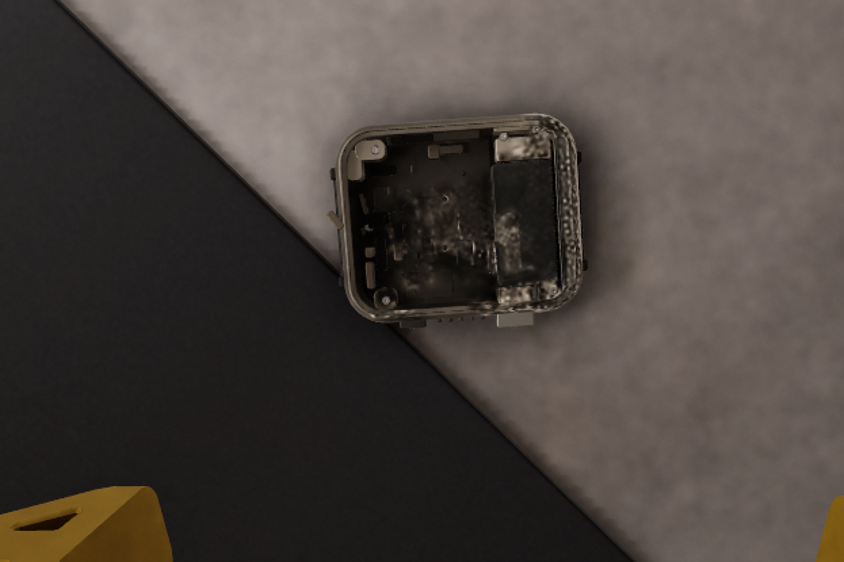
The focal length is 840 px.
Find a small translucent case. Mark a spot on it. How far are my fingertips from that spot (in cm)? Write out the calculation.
Where the fingertips would meet: pixel (489, 518), depth ≈ 9.7 cm
Small translucent case: pixel (428, 255), depth ≈ 15.9 cm
Forward = object depth - fingertip depth = 15.9 - 9.7 = 6.2 cm
Right of the fingertips ≈ -0.9 cm
Down from the fingertips ≈ -3.6 cm
Total distance = √(forward² + right² + down²) = √(6.2² + (-0.9)² + (-3.6)²) = 7.2 cm
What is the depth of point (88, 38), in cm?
15.8
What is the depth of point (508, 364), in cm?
16.7
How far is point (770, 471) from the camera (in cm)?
16.8
